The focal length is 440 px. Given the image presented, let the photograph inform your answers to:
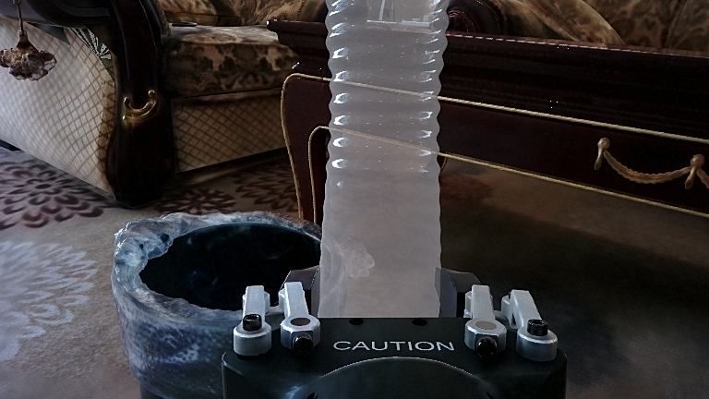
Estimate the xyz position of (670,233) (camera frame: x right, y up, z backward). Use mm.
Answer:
(948, -101, -1324)

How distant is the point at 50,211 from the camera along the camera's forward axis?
1.165 m

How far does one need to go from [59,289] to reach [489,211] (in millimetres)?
1135

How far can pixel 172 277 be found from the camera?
0.551 m

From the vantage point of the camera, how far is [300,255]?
1.935 feet

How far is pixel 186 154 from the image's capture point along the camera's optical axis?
4.258 ft

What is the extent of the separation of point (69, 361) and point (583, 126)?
862mm

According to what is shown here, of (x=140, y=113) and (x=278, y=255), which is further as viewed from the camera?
(x=140, y=113)

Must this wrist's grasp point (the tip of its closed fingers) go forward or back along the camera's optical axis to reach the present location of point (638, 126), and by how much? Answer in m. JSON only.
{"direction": "forward", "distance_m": 0.374}

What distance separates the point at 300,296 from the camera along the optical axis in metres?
0.144

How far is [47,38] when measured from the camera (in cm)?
115.4

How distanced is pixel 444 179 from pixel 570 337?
2.864 feet

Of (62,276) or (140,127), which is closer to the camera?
(62,276)

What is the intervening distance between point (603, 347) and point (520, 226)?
1.691 feet

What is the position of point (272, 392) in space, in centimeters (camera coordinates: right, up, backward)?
(-2.0, -4.6, -10.7)

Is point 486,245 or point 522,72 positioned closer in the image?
point 522,72

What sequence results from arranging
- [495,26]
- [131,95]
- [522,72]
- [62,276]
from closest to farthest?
[522,72], [62,276], [131,95], [495,26]

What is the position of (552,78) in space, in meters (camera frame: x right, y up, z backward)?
(0.287, 0.176, -0.639)

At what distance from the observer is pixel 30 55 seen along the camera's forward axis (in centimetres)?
89.3

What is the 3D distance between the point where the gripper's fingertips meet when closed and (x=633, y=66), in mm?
520

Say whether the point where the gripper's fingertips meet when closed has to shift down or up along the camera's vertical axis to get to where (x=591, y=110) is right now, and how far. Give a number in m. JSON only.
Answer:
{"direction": "up", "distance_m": 0.167}

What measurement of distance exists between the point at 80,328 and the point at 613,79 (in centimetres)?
91.8

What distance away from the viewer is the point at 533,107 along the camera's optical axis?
2.226 ft

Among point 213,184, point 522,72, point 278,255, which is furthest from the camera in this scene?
point 213,184

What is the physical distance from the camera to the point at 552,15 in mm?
1801

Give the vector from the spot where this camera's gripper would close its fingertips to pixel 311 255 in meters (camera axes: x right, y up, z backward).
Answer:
(-0.069, -0.035, -0.340)

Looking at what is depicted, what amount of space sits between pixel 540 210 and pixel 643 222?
316 mm
